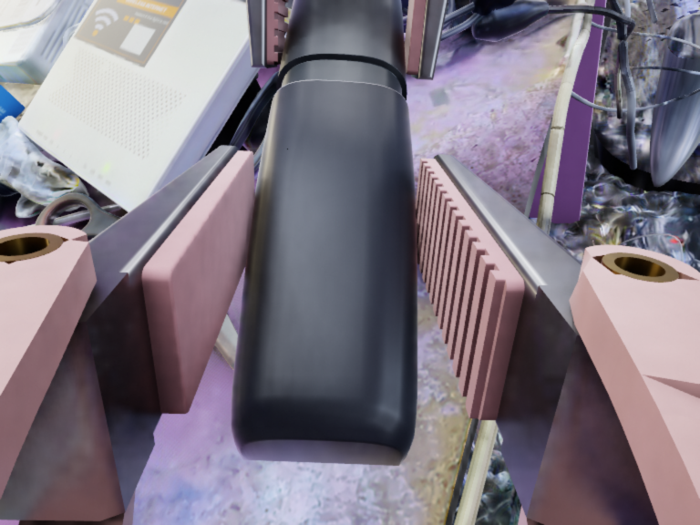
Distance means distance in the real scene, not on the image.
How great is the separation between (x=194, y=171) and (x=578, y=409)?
66 mm

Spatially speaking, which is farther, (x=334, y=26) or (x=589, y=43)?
(x=589, y=43)

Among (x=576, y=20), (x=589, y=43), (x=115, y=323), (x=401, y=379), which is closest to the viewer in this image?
(x=115, y=323)

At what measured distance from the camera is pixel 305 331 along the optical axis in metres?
0.081

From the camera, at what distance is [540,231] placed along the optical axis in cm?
6.5

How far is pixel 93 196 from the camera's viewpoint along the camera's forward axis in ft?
1.219

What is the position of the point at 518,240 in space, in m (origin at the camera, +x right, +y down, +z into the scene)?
(0.021, -0.003, 0.062)

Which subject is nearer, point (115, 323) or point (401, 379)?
point (115, 323)

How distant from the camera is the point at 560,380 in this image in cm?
4.5

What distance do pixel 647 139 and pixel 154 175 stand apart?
4.736ft

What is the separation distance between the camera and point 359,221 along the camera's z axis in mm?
95

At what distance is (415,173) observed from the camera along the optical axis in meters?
0.292

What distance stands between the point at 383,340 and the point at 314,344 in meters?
0.011

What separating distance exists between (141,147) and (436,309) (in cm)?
26.0

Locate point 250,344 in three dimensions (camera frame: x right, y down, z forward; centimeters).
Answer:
(-1.6, 1.3, 8.2)

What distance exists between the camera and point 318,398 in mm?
75

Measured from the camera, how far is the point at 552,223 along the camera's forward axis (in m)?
1.447
